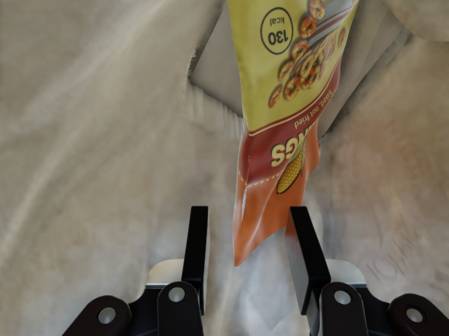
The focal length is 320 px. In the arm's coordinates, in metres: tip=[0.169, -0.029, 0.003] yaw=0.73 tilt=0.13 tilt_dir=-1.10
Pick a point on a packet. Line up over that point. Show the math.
Packet: at (285, 84)
Spot straight below the gripper: (247, 215)
Gap right in the image ≈ 0.012 m
Gap up in the image ≈ 0.051 m
Image right, in the arm's axes = (cos(yaw), sin(yaw)) = (cos(0.73), sin(0.73)) = (0.745, 0.667)
Image up, in the arm's axes = (-sin(yaw), cos(yaw)) = (-0.667, 0.745)
Move = gap right * image right + gap up * image up = 0.012 * (0.745, 0.667) + 0.051 * (-0.667, 0.745) = (-0.025, 0.046) m
Target = tip + move = (0.169, -0.029) + (-0.025, 0.046) = (0.144, 0.017) m
Distance to move = sqrt((-0.025)^2 + 0.046^2) = 0.052 m
Lined up to begin with (within 0.02 m)? 0.052 >= 0.02, so no
